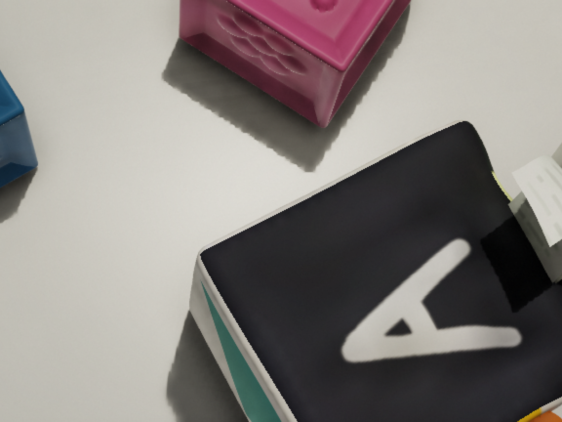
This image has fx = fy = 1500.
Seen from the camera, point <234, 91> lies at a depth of 18 inches.
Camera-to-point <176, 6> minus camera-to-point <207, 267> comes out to 4 inches.
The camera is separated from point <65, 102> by 18 inches.
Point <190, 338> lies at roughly 17 inches from the camera.
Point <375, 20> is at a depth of 16 inches.
